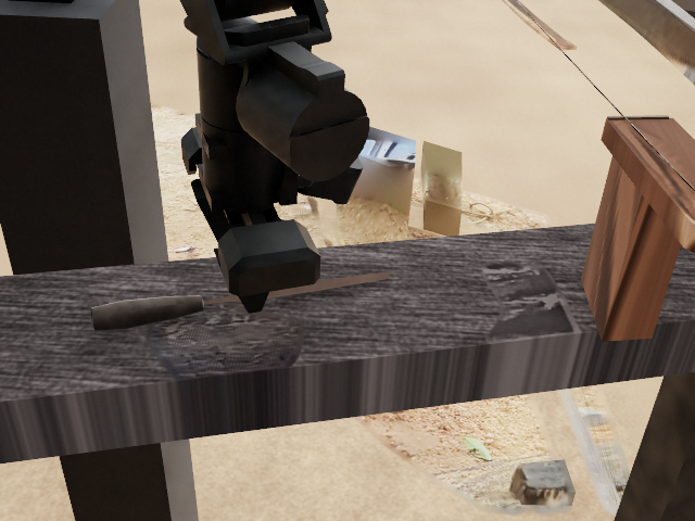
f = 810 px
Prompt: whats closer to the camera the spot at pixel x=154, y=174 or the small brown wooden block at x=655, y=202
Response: The small brown wooden block at x=655, y=202.

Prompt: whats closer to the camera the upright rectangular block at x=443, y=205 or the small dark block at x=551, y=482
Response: The small dark block.

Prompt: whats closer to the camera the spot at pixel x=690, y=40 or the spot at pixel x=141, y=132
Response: The spot at pixel x=690, y=40.

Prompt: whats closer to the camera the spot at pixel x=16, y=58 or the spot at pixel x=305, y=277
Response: The spot at pixel x=305, y=277.

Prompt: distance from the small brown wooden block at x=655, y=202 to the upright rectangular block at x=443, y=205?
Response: Roughly 172.6 cm.

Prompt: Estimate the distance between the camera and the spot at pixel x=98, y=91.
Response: Roughly 79.6 cm.

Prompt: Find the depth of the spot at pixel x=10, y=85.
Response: Roughly 79.5 cm.

